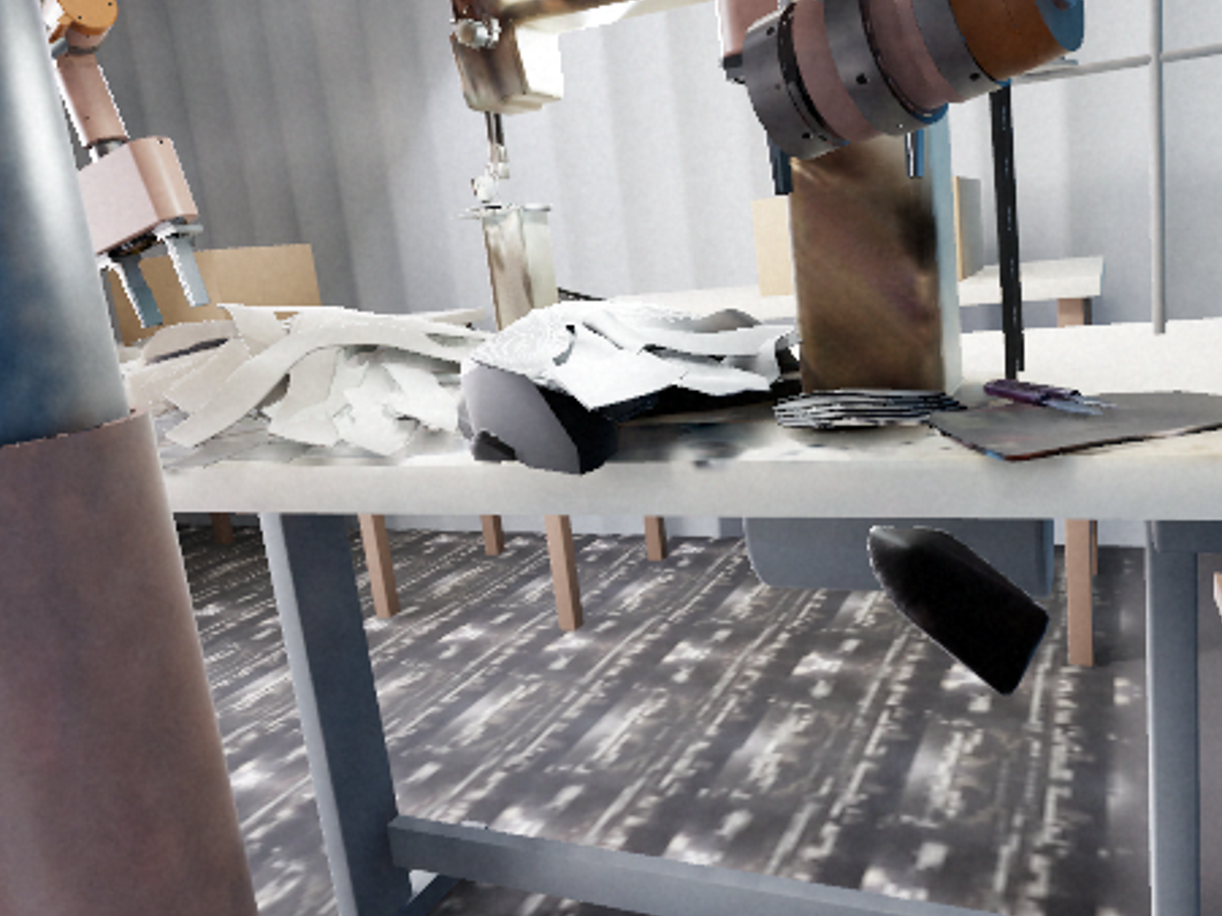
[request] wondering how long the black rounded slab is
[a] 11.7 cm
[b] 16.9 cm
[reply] [a]
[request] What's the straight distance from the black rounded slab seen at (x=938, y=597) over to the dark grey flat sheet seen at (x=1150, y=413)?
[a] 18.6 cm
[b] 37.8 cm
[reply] [a]
